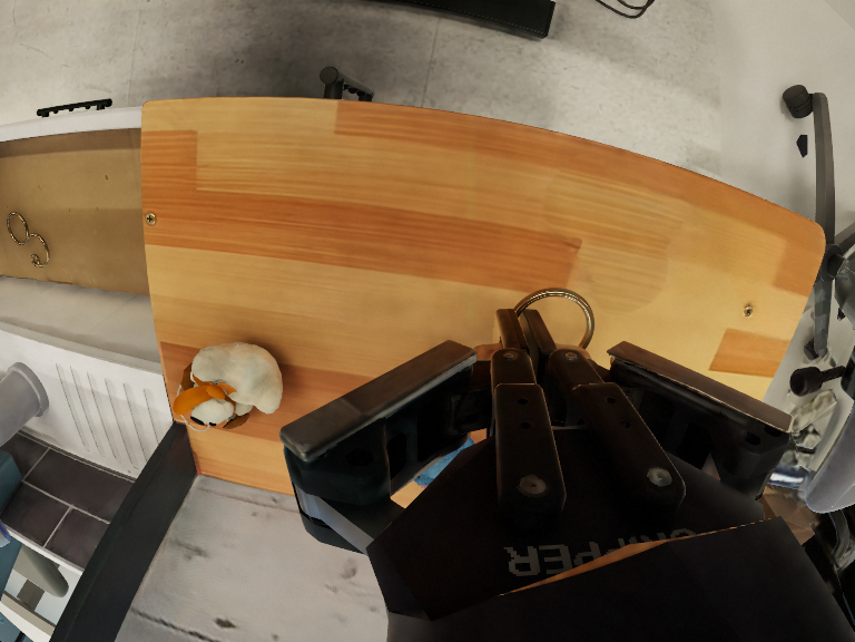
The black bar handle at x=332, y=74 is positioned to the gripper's left.
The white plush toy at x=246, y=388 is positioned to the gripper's left.
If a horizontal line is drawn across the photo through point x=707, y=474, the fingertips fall above it.
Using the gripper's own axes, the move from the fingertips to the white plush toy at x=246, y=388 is 0.125 meters to the left, 0.038 meters down and 0.009 meters forward.
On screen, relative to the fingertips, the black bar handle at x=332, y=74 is higher.
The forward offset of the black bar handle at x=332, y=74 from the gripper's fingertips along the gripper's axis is 0.177 meters.
